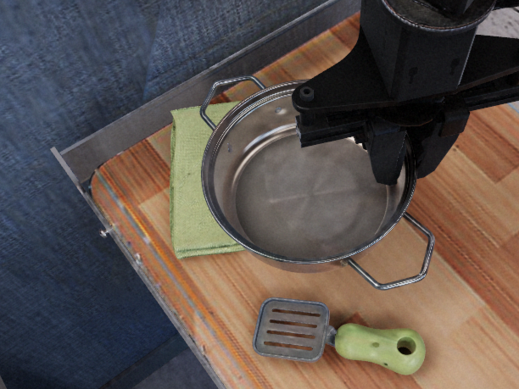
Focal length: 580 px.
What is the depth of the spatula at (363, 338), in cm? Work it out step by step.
True span ~ 8.9 cm
Edges: (256, 324), (424, 346)
Apparent span = sqrt((424 - 256)**2 + (346 - 324)**2) = 169 px
Distance = focal length * true span / apparent span = 580 * 8.9 / 169 = 30.5 cm
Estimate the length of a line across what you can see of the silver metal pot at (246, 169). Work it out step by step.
True span ~ 10.1 cm
Edges: (203, 155), (412, 198)
Apparent span = sqrt((412 - 203)**2 + (198 - 155)**2) = 213 px
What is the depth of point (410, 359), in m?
0.294
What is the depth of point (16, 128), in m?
0.396
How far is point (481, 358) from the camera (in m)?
0.312
